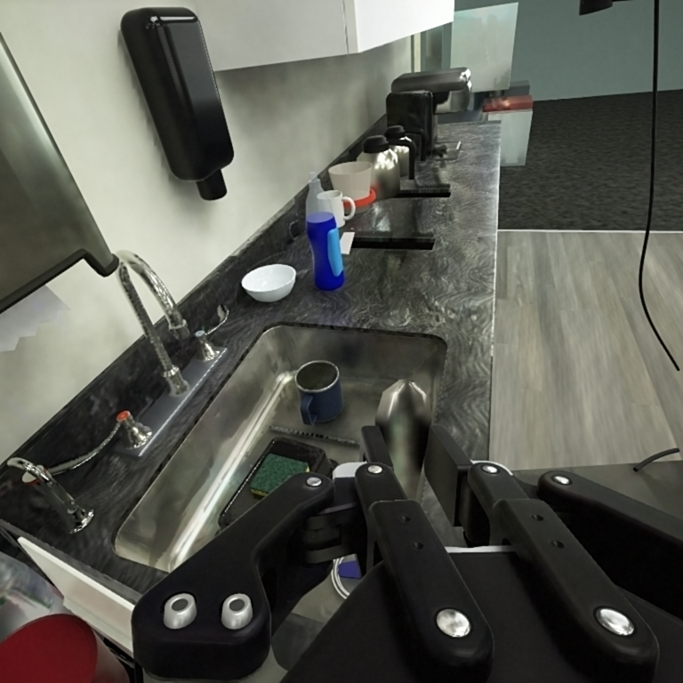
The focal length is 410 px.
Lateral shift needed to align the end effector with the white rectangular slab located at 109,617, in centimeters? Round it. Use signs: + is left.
17
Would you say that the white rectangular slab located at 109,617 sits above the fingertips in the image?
no
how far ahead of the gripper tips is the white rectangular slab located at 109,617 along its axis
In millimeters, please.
73
